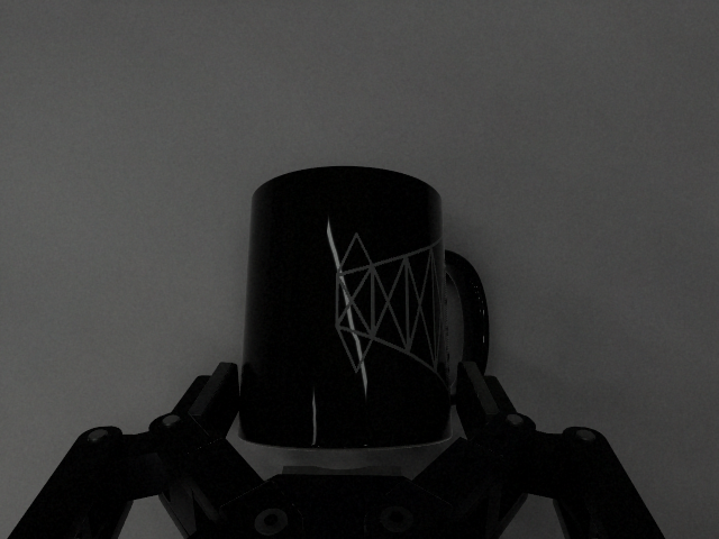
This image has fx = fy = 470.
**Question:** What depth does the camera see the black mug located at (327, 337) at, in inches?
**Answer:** 6.1

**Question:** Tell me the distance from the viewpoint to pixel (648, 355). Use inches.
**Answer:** 10.2

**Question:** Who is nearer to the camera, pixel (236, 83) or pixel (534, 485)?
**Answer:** pixel (534, 485)

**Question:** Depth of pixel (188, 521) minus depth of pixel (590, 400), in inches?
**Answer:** -4.9

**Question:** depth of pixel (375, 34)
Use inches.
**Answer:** 11.0

